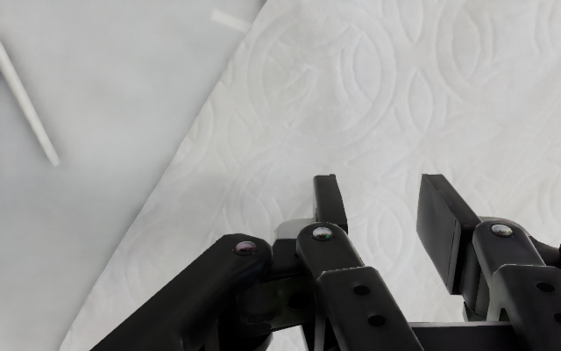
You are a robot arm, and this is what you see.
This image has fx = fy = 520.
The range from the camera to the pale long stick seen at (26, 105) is 20.2 cm.
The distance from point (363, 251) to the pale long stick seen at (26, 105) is 15.1 cm.
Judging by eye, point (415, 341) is 8.1 cm from the camera.
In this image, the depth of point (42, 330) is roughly 24.8 cm.
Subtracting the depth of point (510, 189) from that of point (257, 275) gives -10.8 cm.
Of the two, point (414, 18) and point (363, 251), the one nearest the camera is point (414, 18).
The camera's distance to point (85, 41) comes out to 19.8 cm.
